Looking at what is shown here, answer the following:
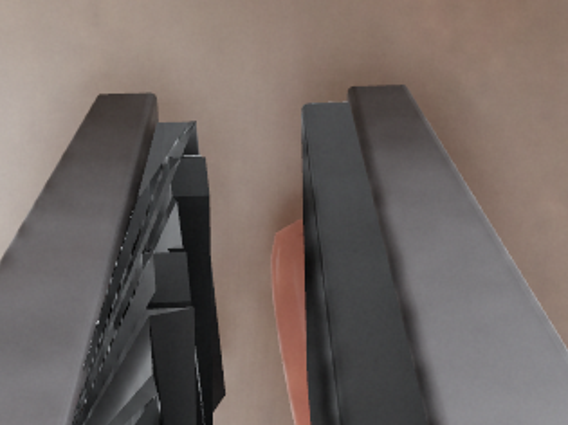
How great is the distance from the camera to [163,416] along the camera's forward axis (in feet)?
0.179

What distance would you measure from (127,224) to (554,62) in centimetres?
3.7

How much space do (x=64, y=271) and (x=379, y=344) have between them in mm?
15

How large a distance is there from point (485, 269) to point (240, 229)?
3.6cm

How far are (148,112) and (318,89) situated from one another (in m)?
0.014

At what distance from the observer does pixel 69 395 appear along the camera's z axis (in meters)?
0.047

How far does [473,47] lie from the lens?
0.089 m

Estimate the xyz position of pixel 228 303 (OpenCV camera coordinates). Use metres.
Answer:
(-0.004, 0.006, 0.091)

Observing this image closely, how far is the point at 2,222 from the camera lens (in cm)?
9.0

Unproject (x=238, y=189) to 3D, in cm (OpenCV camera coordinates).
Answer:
(-0.3, -0.2, 9.0)

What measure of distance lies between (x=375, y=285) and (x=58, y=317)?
14 millimetres

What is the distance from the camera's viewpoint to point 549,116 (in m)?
0.090

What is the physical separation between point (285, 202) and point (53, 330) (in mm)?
40

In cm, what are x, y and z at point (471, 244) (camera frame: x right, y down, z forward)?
(0.8, 0.1, 5.9)

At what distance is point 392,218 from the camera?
2.45 inches

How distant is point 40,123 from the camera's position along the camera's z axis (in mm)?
89

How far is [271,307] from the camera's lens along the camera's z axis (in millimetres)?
92

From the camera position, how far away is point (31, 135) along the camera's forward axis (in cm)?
8.9
